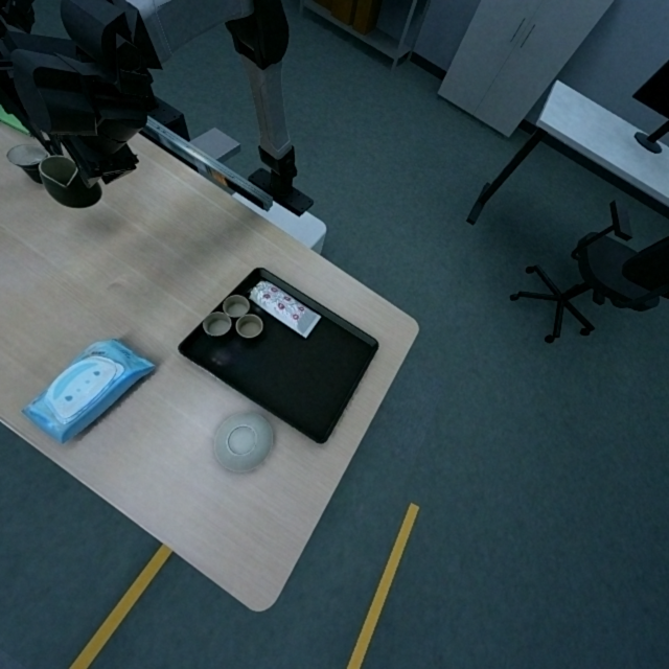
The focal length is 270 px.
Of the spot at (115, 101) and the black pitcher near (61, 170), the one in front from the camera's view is the spot at (115, 101).
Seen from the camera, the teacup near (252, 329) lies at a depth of 62.0 centimeters.
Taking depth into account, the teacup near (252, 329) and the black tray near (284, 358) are 10.0 centimeters apart.
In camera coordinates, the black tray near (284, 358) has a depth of 61.8 centimeters.
